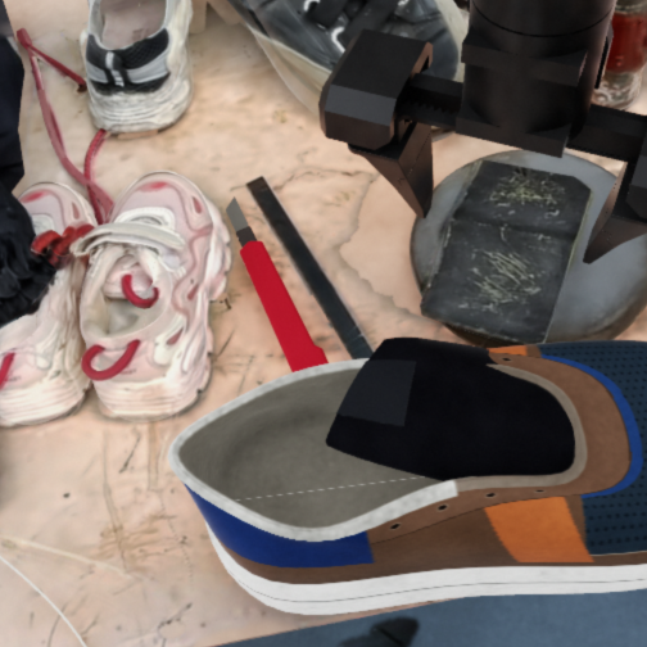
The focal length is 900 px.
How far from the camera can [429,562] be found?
398 millimetres

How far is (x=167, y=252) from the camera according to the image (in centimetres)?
49.7

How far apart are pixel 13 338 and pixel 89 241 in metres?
0.07

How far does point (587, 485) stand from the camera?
381 mm

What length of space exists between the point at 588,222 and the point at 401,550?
234 millimetres

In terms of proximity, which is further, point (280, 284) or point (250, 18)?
point (250, 18)

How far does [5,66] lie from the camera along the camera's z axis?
56.3 cm

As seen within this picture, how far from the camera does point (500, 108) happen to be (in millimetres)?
388

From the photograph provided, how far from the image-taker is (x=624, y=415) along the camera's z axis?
0.40 meters

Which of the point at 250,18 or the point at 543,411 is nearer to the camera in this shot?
the point at 543,411

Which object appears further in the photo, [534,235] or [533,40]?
[534,235]

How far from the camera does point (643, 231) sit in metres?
0.41

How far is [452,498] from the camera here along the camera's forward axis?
369 millimetres

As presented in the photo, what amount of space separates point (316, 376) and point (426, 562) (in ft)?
0.30

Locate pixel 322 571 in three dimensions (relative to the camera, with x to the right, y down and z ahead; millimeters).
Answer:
(-1, 106, 395)

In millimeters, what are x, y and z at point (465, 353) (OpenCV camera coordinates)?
(61, 13, 396)

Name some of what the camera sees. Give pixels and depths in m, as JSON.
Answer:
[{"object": "black metal strip", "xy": [335, 307], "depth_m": 0.522}, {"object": "dark grey sharpening stone", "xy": [525, 247], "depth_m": 0.503}, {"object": "red craft knife", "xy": [290, 324], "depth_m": 0.512}]

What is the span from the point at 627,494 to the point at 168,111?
37.8cm
